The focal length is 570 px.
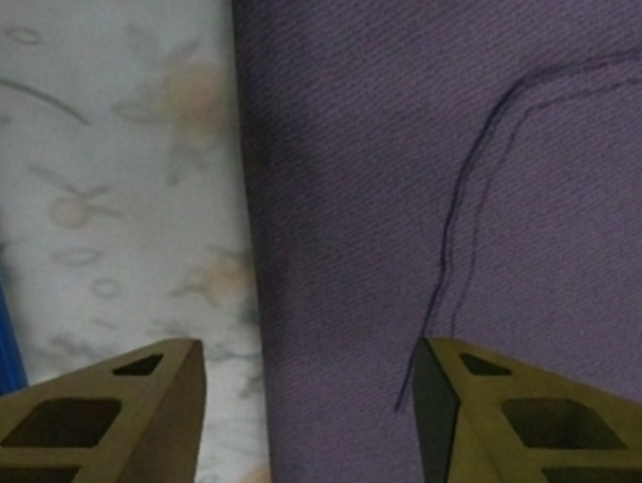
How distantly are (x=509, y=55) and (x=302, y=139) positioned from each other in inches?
1.77

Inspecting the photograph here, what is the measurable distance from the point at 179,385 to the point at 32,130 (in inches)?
2.84

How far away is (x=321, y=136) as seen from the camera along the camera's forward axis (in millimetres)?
117

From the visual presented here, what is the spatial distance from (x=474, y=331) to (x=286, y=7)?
0.093 m

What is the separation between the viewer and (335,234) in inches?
5.15

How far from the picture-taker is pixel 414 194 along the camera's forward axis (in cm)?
12.7

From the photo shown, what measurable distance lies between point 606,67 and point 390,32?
0.149 feet

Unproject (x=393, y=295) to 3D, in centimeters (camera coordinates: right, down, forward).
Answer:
(1.7, 1.2, 14.2)

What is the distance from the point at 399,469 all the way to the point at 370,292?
65 mm

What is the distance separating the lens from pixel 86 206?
0.131 m

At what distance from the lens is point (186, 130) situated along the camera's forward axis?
0.402ft

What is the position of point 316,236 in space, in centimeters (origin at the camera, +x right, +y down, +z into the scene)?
(-0.1, -0.2, 13.1)

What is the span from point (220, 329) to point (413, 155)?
70mm

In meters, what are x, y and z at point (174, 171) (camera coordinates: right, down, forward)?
(-0.034, -0.016, 0.128)

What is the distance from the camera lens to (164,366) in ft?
0.269

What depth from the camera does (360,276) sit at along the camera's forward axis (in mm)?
138

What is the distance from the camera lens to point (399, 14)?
0.105m

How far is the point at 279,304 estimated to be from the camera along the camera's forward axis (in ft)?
0.463
